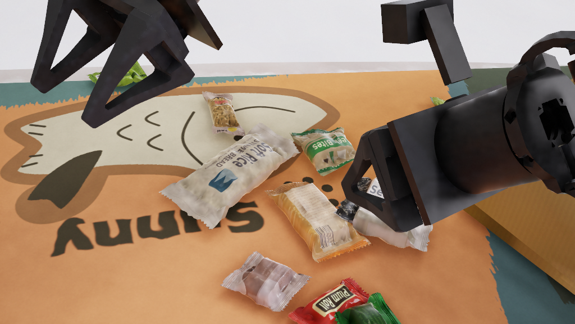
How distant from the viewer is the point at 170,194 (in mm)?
516

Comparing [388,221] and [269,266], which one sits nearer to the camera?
[388,221]

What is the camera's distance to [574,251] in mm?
474

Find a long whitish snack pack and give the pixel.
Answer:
(204, 186)

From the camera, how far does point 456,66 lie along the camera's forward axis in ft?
1.244

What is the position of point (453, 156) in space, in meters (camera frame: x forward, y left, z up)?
(0.364, -0.097, 0.003)

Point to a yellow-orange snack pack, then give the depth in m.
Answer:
[315, 226], 0.494 m

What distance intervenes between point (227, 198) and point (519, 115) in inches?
10.28

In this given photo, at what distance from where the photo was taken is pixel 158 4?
38.8 cm

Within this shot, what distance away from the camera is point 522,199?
49.6 centimetres

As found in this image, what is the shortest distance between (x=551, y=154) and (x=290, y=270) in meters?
0.209

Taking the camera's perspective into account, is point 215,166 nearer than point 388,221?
No

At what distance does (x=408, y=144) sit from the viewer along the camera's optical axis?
1.204ft

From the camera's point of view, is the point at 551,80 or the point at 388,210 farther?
the point at 388,210

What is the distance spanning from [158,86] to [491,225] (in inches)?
12.19

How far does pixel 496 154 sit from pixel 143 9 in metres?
0.229

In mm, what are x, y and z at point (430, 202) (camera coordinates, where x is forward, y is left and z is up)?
(366, -84, -24)

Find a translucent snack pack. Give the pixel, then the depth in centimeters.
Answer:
(258,273), 45.4 centimeters

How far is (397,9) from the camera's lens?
1.244 ft

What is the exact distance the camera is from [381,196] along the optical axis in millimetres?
528

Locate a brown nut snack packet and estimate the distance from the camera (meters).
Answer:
(217,107), 0.616 meters
